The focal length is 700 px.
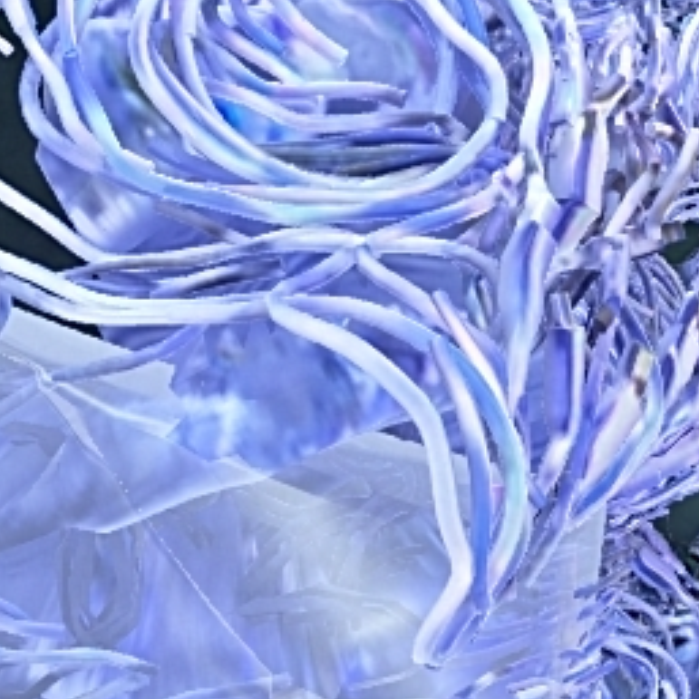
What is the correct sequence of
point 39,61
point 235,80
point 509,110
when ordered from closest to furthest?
point 39,61 < point 235,80 < point 509,110

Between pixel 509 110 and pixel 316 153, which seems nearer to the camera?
pixel 316 153

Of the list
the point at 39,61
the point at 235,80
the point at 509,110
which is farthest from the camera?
the point at 509,110

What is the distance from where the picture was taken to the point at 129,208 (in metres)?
0.166

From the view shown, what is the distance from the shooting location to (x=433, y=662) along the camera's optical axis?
11.5cm

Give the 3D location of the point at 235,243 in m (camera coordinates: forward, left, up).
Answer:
(0.129, 0.022, 0.020)

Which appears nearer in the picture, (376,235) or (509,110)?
(376,235)

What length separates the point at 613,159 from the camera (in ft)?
0.466

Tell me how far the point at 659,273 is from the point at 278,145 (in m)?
0.173

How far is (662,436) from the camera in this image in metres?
0.181

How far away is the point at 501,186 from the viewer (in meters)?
0.122

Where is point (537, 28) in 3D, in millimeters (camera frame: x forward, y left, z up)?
(126, -37, 64)

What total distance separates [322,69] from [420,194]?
0.038 meters

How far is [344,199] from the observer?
125mm

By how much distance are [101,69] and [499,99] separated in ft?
0.269

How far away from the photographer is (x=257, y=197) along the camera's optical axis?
12.5cm

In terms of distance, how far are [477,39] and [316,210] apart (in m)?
0.048

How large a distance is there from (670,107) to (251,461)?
131 mm

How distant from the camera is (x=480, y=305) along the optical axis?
128 millimetres

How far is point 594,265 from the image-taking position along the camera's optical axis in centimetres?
13.9

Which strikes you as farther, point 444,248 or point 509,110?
point 509,110

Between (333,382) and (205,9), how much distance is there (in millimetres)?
81

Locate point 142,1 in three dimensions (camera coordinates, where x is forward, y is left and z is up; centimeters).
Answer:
(11.5, 4.0, 6.3)
